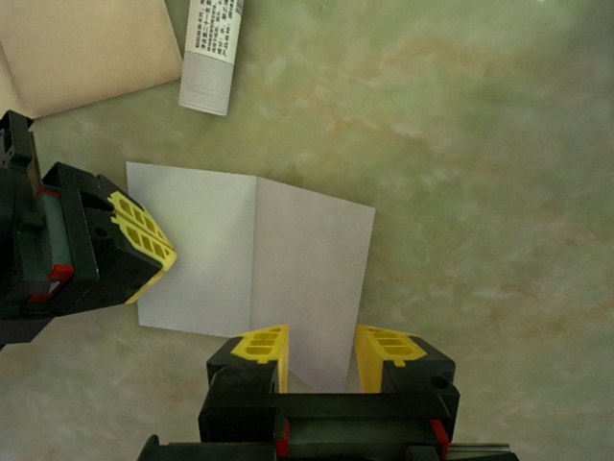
The glue stick at pixel 207,33 lies at roughly 15.8 centimetres from the camera.
In this image, the depth of the point at 503,178 is roughly 19.1 centimetres.
Seen from the camera, the point at 266,402 lies at a depth of 9.1 centimetres.
The Euclidean distance from the glue stick at pixel 207,33 to the point at 194,424 measures 29.2 centimetres.
Of the point at 194,424 and the point at 23,176, the lower depth value goes to the point at 23,176.
The point at 119,83 has a depth from the camera of 18.9 centimetres.
The camera sees the point at 156,84 at a depth of 19.1 centimetres.
The depth at the point at 587,176 is 18.6 centimetres.
